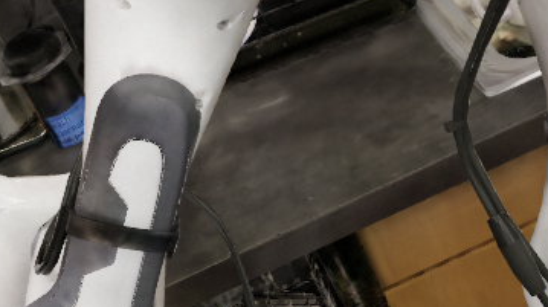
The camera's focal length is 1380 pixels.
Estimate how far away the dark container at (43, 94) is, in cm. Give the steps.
Real size ~ 15.1 cm
Endpoints: (23, 30), (60, 147)
Size in pixels = sqrt((60 - 23)**2 + (147 - 30)**2) = 123 px
Depth = focal length * real size / size in pixels = 1380 * 15.1 / 123 = 169.4 cm
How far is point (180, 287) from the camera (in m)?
1.43
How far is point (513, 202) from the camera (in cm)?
148.4
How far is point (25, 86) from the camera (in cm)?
166.8
